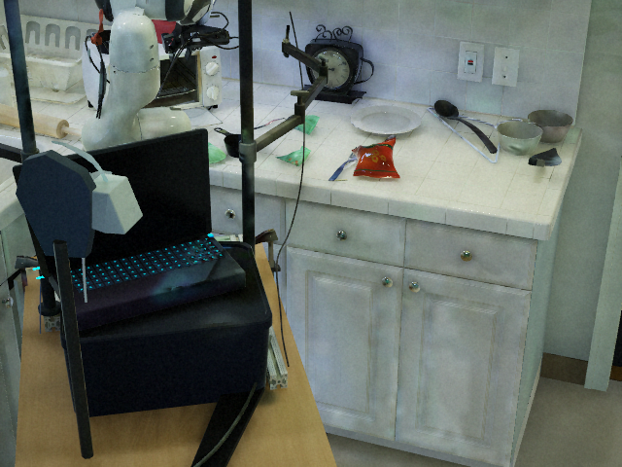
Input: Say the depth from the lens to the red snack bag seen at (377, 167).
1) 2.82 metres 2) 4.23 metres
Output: 1
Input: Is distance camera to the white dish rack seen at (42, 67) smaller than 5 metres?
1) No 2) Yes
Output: 2
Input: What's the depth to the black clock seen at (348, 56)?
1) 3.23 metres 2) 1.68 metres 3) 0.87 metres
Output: 1
